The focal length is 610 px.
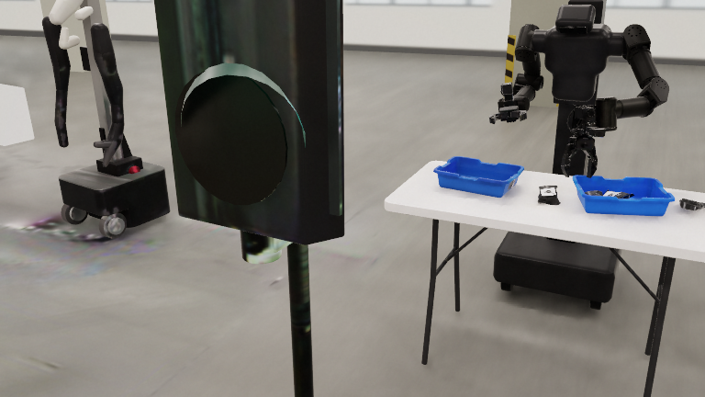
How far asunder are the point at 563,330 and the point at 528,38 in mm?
1363

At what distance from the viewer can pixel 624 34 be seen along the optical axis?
255.1 centimetres

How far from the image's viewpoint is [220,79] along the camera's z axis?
1014mm

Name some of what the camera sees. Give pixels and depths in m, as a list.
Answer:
- blue bin [451, 176]: 2.499 m

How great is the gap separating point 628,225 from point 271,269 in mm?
2015

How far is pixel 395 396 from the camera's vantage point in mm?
2476

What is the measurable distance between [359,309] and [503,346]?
737 millimetres

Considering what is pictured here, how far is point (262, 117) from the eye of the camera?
997 millimetres

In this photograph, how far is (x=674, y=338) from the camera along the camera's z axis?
281.4 centimetres

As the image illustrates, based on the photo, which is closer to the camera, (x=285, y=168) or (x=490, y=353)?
(x=285, y=168)

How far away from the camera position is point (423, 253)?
12.127 feet

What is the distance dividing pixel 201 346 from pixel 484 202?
145.0 centimetres

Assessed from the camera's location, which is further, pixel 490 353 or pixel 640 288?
pixel 640 288

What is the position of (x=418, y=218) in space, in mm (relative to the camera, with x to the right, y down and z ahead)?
(450, 135, 4205)

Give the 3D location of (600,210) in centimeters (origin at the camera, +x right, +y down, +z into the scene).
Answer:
(91.0, 4.5, 224.8)

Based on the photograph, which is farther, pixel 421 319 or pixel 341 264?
pixel 341 264

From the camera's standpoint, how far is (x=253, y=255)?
3.927 ft

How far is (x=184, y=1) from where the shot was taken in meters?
1.024
